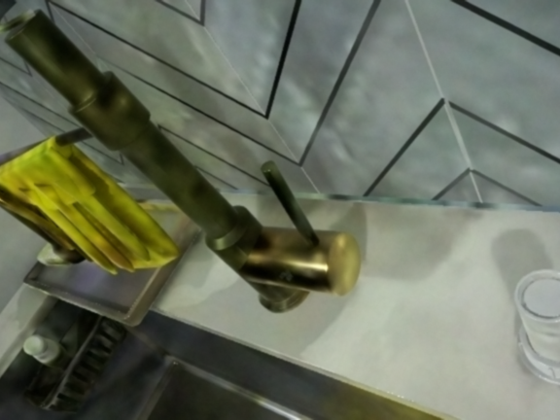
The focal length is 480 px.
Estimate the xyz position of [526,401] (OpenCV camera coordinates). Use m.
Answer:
(0.135, 0.105, 0.262)

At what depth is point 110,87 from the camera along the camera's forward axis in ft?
0.841

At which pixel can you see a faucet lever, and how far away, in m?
(275, 178), 0.270 m

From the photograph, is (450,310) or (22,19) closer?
(22,19)

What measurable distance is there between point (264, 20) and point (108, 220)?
0.597 feet

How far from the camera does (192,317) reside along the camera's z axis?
0.440m

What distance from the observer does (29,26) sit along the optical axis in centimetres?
22.8

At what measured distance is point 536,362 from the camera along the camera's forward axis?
0.261 metres

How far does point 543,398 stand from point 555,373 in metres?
0.015

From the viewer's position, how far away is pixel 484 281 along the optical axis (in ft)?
1.045

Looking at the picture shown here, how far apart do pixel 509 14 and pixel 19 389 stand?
64.3 centimetres

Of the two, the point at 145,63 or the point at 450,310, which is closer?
the point at 450,310

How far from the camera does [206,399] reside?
26.53 inches

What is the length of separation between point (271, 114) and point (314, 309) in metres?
0.159

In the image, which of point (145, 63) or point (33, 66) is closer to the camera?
point (33, 66)

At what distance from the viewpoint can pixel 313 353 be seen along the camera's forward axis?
13.78 inches

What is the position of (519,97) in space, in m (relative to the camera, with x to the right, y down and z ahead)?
(0.132, -0.062, 0.264)

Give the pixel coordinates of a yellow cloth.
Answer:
[72,185]

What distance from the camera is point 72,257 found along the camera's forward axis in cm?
46.9
